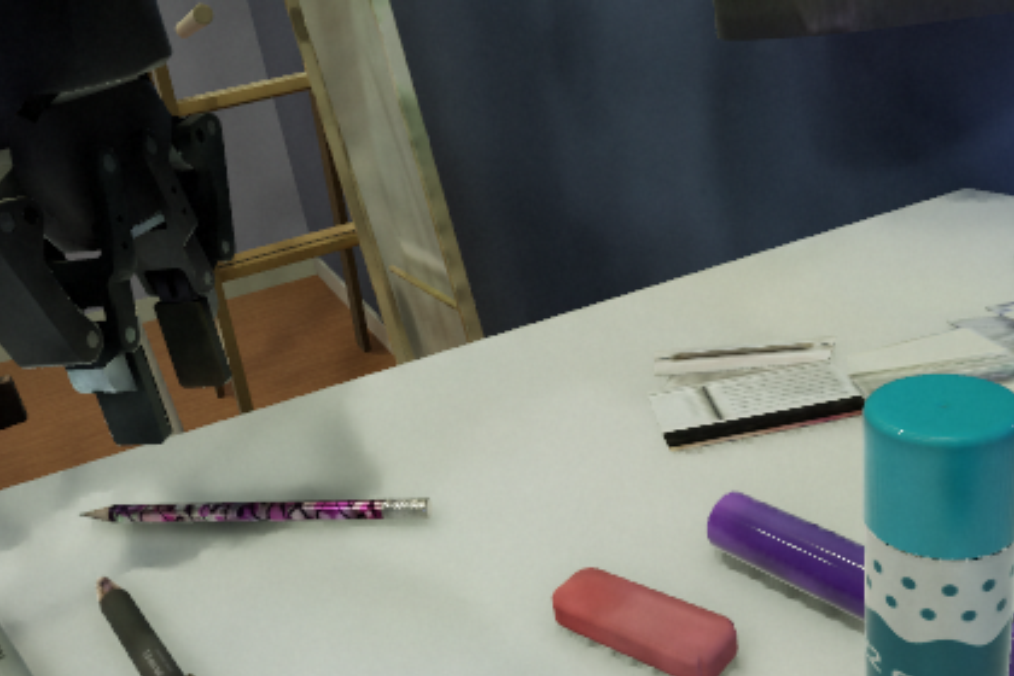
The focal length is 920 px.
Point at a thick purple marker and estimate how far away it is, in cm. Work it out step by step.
Location: (778, 532)
Opposite edges: (779, 581), (808, 521)
Size in pixels = √((808 − 779)² + (581 − 521)²) = 67 px
True size ≈ 2.0 cm
Distance from the camera = focal length × true size ÷ size in pixels = 920 × 2.0 ÷ 67 = 27.5 cm
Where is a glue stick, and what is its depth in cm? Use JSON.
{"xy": [928, 653], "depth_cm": 17.4}
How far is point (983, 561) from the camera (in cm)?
16.3
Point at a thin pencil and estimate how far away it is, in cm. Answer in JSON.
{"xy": [312, 513], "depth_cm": 36.6}
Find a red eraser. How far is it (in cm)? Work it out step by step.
Location: (657, 640)
Opposite edges: (560, 586), (731, 659)
Size in pixels = √((731 − 560)² + (659 − 586)²) = 186 px
True size ≈ 5.6 cm
Distance from the camera = focal length × true size ÷ size in pixels = 920 × 5.6 ÷ 186 = 27.7 cm
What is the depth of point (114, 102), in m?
0.315
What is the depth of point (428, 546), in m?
0.339
